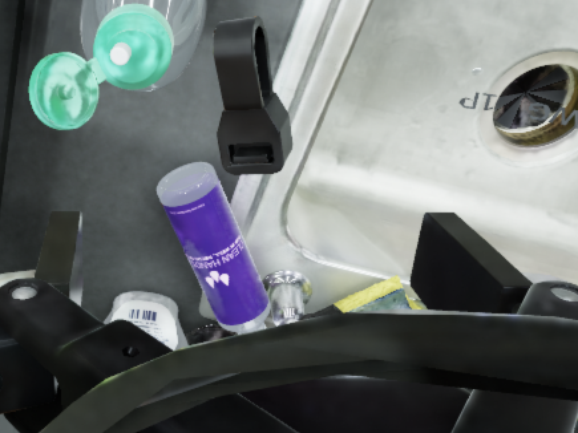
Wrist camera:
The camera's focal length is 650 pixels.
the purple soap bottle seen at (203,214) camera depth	485 millimetres
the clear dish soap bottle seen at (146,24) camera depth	234 millimetres
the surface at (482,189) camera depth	715 millimetres
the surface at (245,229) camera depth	549 millimetres
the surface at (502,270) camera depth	147 millimetres
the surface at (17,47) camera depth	440 millimetres
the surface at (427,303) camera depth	171 millimetres
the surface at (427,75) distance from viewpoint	643 millimetres
